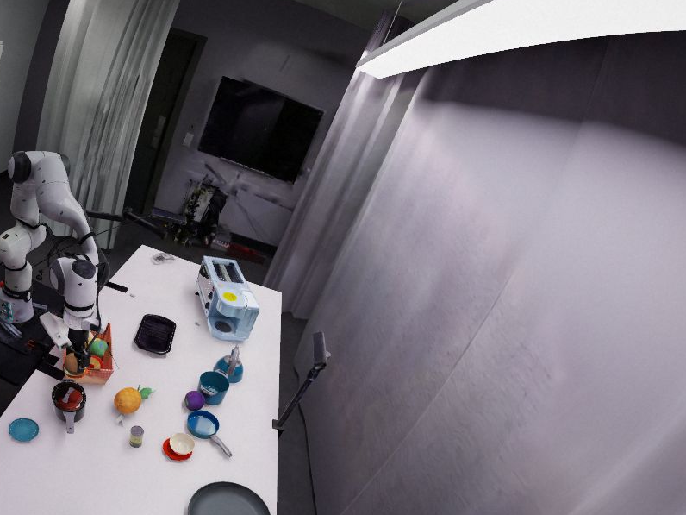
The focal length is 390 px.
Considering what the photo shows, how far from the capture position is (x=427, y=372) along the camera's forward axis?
1.44 metres

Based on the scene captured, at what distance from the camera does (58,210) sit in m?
0.88

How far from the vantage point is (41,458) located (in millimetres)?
766

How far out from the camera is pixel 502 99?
4.830 ft

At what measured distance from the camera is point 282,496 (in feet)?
6.10

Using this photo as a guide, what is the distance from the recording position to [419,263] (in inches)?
69.75

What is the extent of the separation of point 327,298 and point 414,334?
3.905ft

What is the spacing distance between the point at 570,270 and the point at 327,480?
1.60m

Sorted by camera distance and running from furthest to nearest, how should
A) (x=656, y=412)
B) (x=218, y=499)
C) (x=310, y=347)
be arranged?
(x=310, y=347)
(x=218, y=499)
(x=656, y=412)

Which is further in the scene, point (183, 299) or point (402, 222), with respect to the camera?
point (402, 222)

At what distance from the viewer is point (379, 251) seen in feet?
7.13

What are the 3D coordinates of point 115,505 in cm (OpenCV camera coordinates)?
(-59.7, 68.3, 78.2)

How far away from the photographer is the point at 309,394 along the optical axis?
2.47 metres

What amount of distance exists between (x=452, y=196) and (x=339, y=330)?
110.1 centimetres

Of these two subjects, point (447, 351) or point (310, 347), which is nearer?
point (447, 351)

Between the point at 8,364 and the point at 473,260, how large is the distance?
175.5 cm

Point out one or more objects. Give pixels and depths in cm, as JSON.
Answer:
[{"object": "light blue toaster oven", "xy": [216, 293], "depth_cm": 169.6}, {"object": "orange pineapple toy", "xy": [127, 399], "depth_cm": 105.5}, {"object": "small blue frying pan", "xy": [202, 425], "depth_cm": 120.6}, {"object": "black tray", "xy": [161, 338], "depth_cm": 150.3}]

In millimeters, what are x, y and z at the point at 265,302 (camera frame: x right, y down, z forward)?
(-437, 256, 2184)
